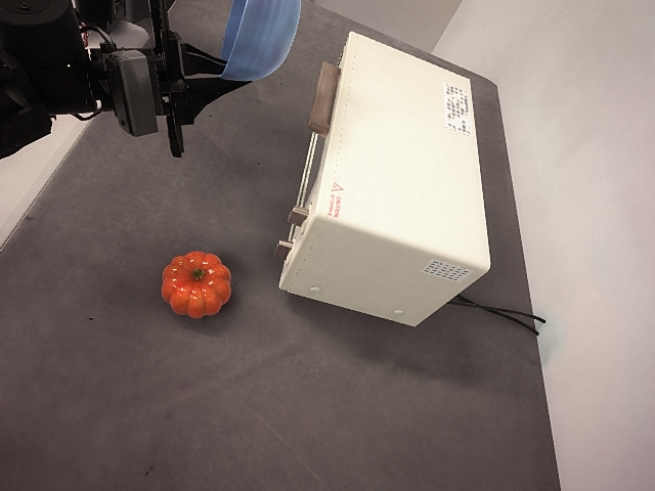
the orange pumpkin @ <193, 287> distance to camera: 490 millimeters
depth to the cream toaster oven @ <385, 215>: 441 millimeters
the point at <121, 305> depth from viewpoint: 506 millimeters
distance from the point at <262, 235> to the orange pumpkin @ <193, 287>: 159 millimeters
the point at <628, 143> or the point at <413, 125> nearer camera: the point at <413, 125>
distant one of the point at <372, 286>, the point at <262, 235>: the point at <262, 235>
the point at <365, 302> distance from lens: 549 millimeters
